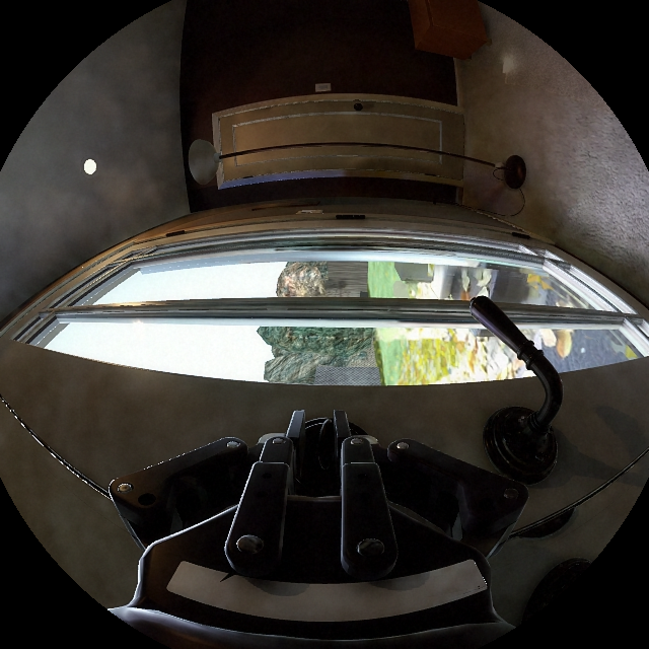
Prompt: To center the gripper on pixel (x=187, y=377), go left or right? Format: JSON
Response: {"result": "left"}

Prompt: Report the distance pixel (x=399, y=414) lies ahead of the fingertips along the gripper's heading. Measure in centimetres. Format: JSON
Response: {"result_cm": 2.6}

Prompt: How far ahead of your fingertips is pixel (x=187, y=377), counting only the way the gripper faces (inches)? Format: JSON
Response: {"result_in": 2.4}

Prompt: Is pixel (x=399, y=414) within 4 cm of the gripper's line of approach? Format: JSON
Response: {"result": false}

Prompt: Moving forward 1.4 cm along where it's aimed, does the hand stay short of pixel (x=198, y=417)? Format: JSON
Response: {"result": true}

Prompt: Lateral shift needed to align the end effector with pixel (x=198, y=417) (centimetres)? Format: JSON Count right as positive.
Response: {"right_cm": -9.4}

